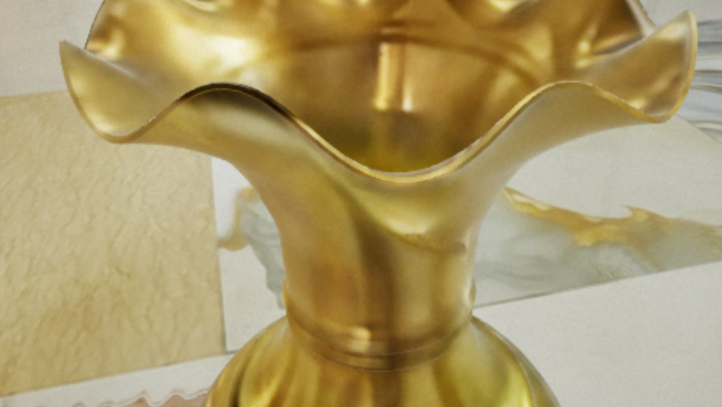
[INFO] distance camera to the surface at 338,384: 14.4 cm
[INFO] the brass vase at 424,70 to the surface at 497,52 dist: 1.9 cm
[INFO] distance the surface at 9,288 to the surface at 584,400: 49.2 cm
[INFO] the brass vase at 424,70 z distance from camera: 15.4 cm
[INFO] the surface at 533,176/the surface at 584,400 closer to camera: The surface at 584,400
